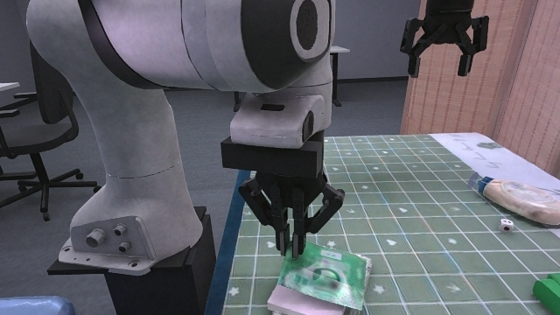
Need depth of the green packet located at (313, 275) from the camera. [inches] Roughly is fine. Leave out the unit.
16
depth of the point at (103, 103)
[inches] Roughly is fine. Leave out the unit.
15
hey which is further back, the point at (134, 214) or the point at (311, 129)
point at (134, 214)
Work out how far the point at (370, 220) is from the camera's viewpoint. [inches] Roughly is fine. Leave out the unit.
23
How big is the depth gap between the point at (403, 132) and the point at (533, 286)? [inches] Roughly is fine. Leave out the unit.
49
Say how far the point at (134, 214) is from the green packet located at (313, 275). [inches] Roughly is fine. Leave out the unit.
11
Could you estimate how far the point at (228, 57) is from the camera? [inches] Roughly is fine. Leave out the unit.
8
